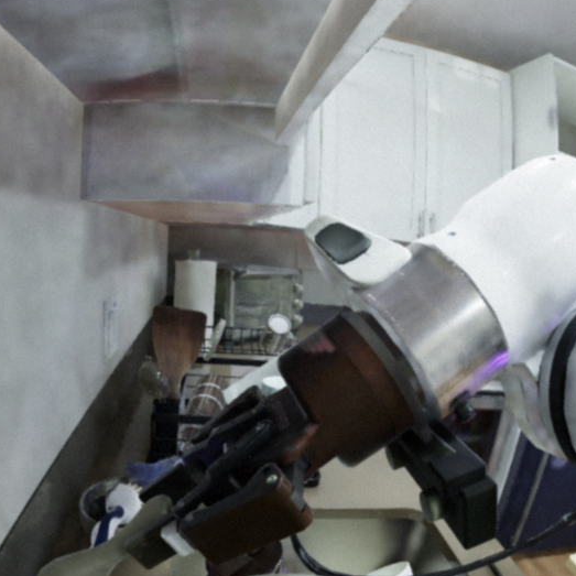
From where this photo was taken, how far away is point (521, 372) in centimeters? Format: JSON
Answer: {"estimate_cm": 24.9}
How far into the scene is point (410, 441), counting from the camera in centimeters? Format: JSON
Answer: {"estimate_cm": 25.4}
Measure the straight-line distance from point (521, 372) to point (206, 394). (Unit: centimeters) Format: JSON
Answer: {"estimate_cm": 61.3}
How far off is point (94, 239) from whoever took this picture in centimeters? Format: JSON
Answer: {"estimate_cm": 70.4}
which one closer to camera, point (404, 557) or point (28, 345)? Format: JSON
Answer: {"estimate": "point (28, 345)"}
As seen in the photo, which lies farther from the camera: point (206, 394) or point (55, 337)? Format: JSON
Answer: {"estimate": "point (206, 394)"}
